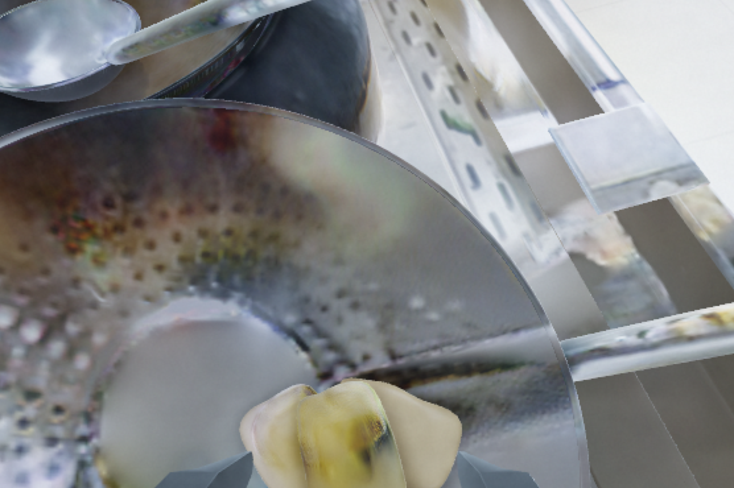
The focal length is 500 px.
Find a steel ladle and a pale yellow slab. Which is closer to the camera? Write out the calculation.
Steel ladle: at (56, 45), depth: about 38.6 cm
Pale yellow slab: at (359, 449), depth: about 26.2 cm
Depths: 26.2 < 38.6
Closer to the camera: pale yellow slab
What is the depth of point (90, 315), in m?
0.250
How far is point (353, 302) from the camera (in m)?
0.312
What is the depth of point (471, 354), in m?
0.286
